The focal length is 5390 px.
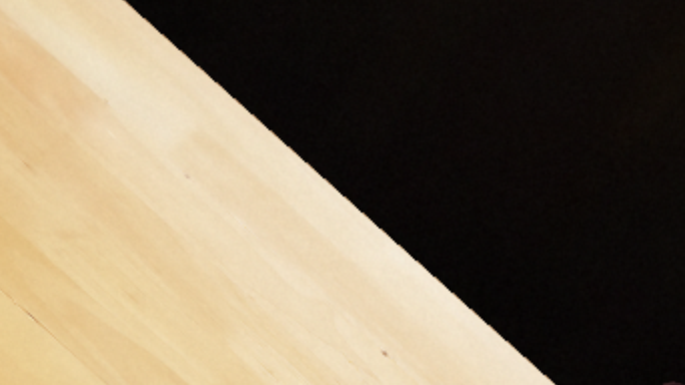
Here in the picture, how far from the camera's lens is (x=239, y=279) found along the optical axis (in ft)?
10.36

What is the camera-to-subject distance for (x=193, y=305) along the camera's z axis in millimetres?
3089

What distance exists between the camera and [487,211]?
360.5 cm

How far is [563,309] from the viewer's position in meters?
3.59

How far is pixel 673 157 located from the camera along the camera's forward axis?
353.7 cm

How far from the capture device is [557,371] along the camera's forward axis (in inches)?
141.72

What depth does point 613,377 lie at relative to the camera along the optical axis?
3.59m

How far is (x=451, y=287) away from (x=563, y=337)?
8.6 cm

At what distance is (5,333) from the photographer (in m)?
2.90

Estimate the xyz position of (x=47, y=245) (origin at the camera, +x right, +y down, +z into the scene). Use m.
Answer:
(-0.165, 0.030, 3.022)

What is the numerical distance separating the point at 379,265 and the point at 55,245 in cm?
33.9

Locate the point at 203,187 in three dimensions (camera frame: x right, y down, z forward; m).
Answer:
(-0.083, -0.003, 3.225)

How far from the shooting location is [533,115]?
3.58 metres

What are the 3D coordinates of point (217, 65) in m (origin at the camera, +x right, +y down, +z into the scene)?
(-0.085, -0.086, 3.650)

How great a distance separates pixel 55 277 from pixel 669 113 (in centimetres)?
66.1
